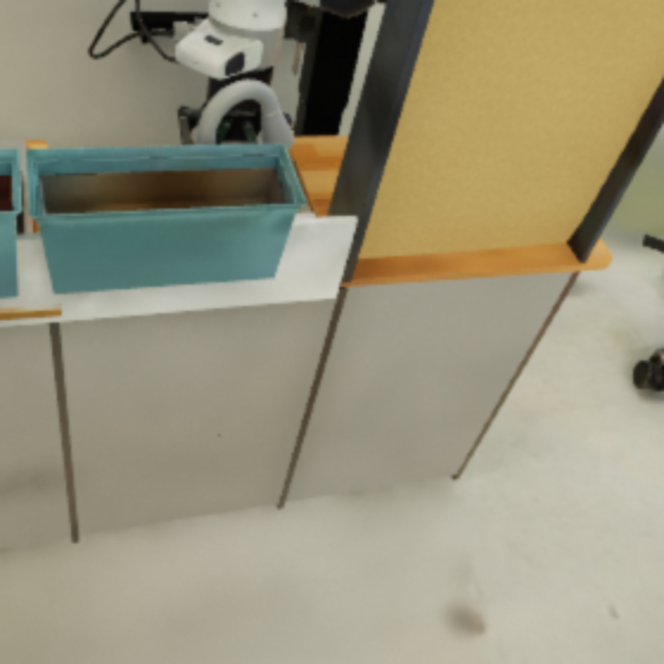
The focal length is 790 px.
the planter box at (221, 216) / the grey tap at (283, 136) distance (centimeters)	16.4
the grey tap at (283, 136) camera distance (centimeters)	87.9
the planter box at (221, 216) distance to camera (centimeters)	76.7
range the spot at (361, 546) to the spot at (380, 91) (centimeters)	83.8
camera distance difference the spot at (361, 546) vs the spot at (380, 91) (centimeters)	58.0
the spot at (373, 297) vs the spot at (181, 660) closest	spot at (373, 297)
